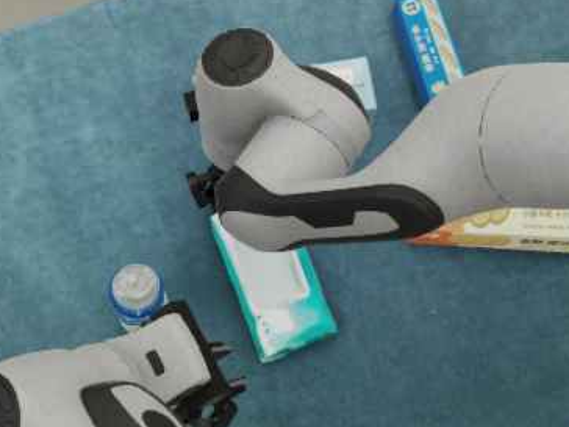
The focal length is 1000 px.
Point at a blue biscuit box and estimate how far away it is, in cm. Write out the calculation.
Position in the image: (424, 61)
Endpoints: (405, 54), (451, 38)
Size in the image = √((451 − 405)² + (54 − 38)²) = 49 px
True size ≈ 6.0 cm
Depth = focal length × true size / size in the image = 1000 × 6.0 / 49 = 122.4 cm
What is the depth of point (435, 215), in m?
0.794
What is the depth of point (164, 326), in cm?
82.6
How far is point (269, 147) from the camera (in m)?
0.942
